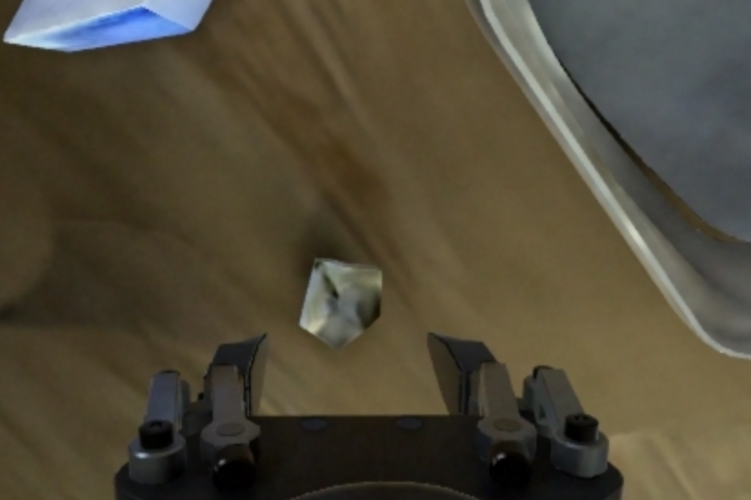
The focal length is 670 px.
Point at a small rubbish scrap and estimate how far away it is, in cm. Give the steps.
Pixel: (346, 302)
Endpoints: (305, 300), (379, 312)
Size in the image = sqrt((379 - 305)^2 + (312 - 300)^2) = 75 px
Actual size: about 3.3 cm
Distance from the camera = focal length * actual size / size in the image = 670 * 3.3 / 75 = 29.5 cm
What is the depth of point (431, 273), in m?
0.305
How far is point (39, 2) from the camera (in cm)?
21.0
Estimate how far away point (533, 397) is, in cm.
16.2
